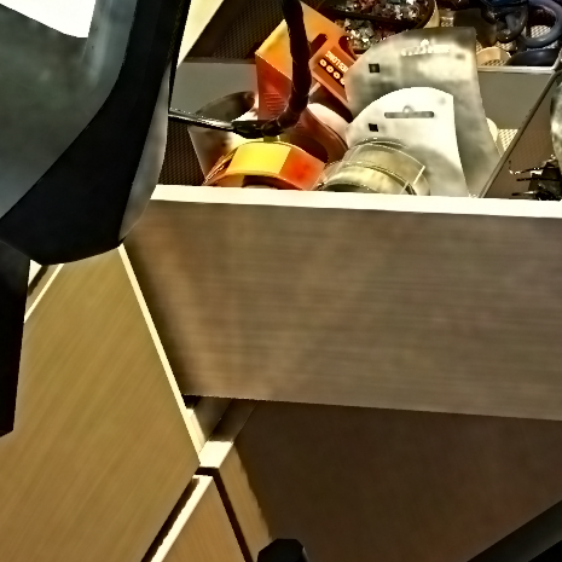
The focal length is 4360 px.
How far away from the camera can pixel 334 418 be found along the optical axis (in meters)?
2.734

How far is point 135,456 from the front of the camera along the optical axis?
2526 mm

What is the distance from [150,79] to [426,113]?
67.8 cm

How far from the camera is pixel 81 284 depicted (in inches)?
97.06

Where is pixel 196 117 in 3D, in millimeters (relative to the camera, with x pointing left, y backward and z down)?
(41, -2121, -79)

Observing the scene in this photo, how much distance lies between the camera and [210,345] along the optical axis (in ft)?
8.436

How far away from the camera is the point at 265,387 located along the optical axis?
2576 mm

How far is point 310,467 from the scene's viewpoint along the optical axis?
270.9cm

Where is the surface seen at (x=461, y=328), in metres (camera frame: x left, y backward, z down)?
(-0.102, -2.473, 0.027)

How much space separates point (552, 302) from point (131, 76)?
21.85 inches

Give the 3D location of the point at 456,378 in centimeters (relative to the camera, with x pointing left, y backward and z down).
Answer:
(-10.1, -250.3, 5.6)

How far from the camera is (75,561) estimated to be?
2472 mm

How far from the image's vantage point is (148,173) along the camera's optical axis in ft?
6.441

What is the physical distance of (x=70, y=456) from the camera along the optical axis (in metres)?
2.463
